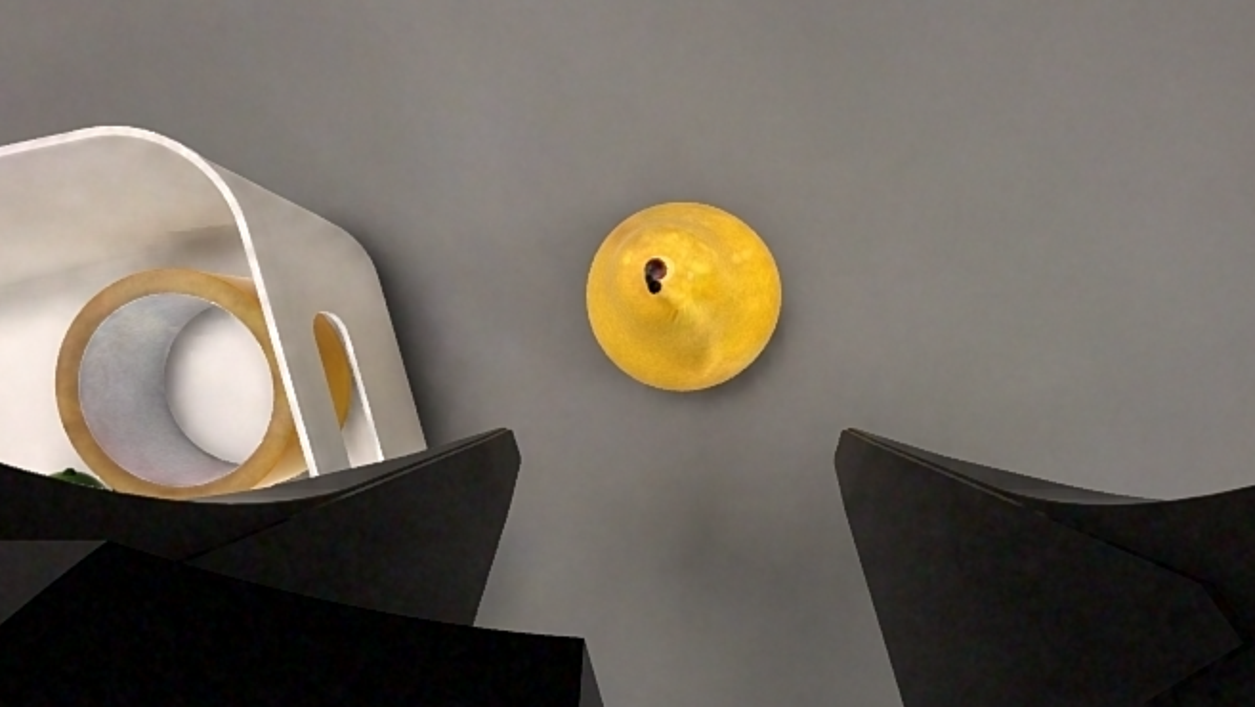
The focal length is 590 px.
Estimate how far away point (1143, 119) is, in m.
0.267
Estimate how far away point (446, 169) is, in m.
0.266
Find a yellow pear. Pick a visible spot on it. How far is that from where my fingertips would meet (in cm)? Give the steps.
Where the fingertips would meet: at (677, 443), depth ≈ 13.6 cm
Yellow pear: at (663, 264), depth ≈ 17.8 cm
Ahead = object depth - fingertip depth = 17.8 - 13.6 = 4.2 cm
Right of the fingertips ≈ -0.4 cm
Down from the fingertips ≈ -4.9 cm
Distance = √(ahead² + right² + down²) = √(4.2² + (-0.4)² + (-4.9)²) = 6.5 cm
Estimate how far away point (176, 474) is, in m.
0.243
